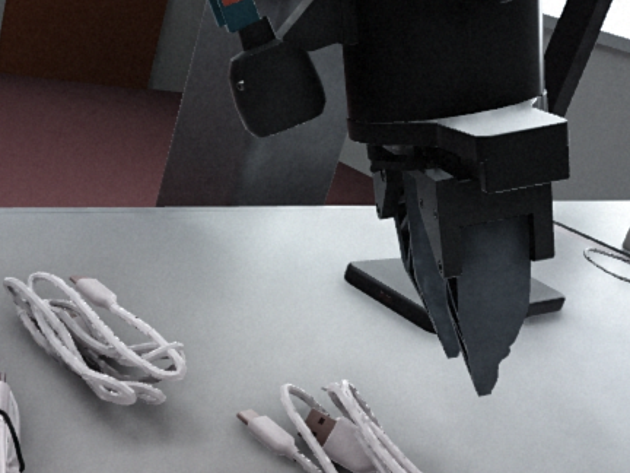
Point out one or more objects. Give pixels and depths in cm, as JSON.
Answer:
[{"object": "white cable", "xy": [362, 437], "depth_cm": 30.9}]

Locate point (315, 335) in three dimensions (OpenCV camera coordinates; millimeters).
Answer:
(0, 49, 421)

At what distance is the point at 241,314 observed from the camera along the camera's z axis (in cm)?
41.7

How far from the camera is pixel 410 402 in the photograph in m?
0.384

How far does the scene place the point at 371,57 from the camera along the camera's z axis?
0.278 metres

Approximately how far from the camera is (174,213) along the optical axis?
1.735ft

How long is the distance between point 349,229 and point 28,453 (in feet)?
1.234

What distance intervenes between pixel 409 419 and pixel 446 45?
0.170m

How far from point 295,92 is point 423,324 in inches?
8.73

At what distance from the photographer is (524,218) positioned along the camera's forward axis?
0.903ft

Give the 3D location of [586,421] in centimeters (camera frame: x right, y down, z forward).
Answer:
(13.3, 9.1, 42.5)

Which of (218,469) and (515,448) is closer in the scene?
(218,469)

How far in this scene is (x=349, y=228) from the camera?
2.025ft

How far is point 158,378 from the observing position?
0.976ft

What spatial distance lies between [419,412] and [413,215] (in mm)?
97

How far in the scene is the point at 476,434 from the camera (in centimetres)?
37.5

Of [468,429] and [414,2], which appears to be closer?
[414,2]
